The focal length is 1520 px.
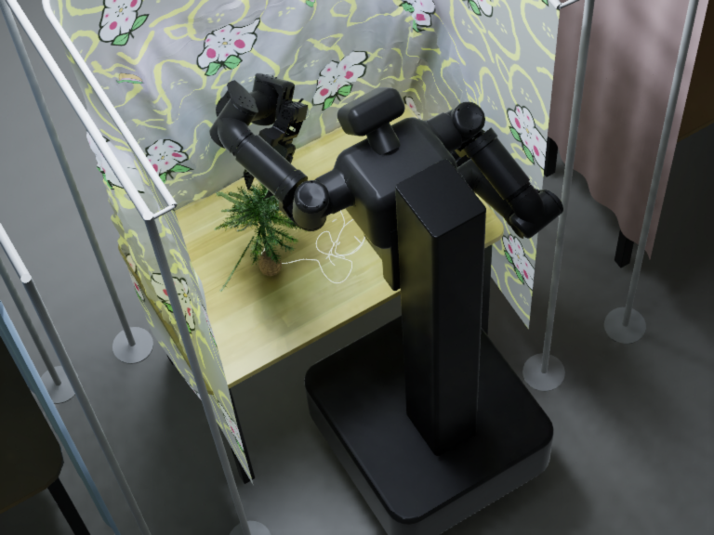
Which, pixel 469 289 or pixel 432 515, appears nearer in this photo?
pixel 469 289

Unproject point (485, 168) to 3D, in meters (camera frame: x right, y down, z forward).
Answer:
(0.324, -0.249, 3.826)

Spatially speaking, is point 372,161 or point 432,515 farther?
point 432,515

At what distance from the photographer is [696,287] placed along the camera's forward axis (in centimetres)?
520.3

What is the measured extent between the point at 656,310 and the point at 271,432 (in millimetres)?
1365

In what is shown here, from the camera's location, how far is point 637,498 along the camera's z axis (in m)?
4.83

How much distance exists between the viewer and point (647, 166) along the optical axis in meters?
4.53

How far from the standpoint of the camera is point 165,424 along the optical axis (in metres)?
5.04

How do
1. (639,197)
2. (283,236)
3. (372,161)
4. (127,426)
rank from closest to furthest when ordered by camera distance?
(372,161) → (283,236) → (639,197) → (127,426)

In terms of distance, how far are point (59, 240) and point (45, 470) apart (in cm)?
143.5

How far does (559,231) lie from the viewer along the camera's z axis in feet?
14.07

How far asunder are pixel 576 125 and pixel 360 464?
4.334ft

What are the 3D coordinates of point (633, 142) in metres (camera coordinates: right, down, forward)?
(0.824, -0.373, 4.538)

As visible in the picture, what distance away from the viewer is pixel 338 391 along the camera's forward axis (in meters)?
4.71

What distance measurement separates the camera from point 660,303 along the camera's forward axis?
517.9 cm

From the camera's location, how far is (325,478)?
4.91 metres

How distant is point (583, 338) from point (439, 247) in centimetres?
170.0

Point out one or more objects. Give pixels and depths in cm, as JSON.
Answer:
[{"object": "small green artificial tree", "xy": [267, 208], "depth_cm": 417.1}]
